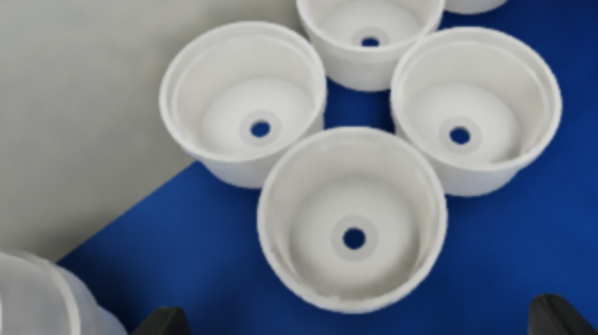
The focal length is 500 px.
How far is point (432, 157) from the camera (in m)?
0.140
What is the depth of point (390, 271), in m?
0.152
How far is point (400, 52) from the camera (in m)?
0.161
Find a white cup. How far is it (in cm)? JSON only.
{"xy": [336, 171], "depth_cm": 16.2}
